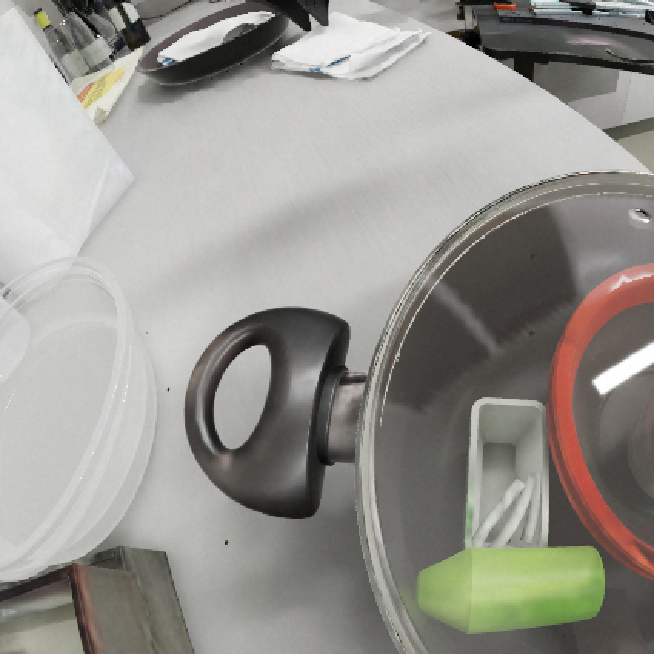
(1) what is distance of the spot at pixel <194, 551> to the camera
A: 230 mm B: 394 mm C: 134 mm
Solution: A
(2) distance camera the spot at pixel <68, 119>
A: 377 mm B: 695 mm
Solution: A
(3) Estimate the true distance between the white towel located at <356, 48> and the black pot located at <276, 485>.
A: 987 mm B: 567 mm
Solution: B
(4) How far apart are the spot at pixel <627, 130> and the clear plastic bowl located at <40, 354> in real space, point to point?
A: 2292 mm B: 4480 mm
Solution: A
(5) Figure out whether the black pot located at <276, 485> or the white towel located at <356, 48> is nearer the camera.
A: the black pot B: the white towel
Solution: A
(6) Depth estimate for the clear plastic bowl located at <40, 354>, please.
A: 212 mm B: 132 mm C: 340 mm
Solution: C
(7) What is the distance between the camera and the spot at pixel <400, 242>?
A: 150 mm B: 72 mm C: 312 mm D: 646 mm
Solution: C
